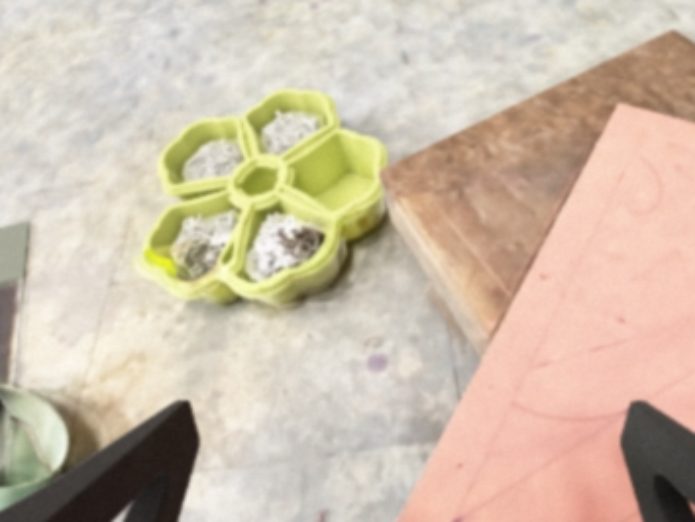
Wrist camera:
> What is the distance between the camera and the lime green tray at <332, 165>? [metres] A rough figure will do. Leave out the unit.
0.47
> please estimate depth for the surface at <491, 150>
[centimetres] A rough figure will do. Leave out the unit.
30
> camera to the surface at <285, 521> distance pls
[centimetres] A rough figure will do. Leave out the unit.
35
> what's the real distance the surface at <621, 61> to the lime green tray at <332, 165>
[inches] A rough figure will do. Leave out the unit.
10
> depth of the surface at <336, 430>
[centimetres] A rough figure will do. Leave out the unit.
37
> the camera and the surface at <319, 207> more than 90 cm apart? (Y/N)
N
